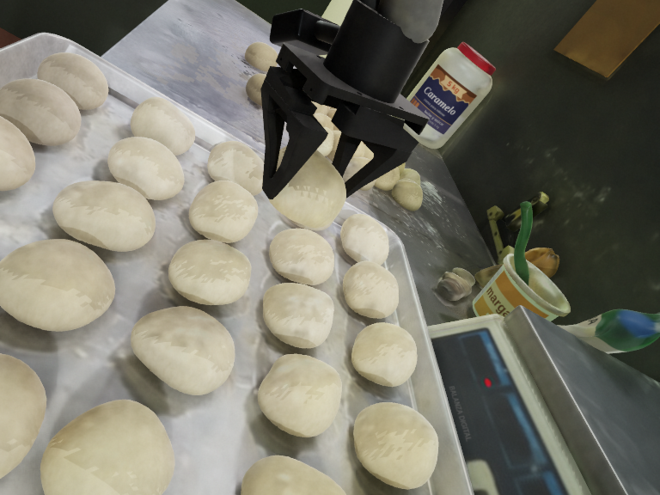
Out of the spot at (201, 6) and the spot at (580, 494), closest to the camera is the spot at (580, 494).
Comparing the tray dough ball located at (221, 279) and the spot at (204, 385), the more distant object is the tray dough ball located at (221, 279).
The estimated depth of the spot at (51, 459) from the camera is 22.1 cm.
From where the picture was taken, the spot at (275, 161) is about 36.5 cm away.
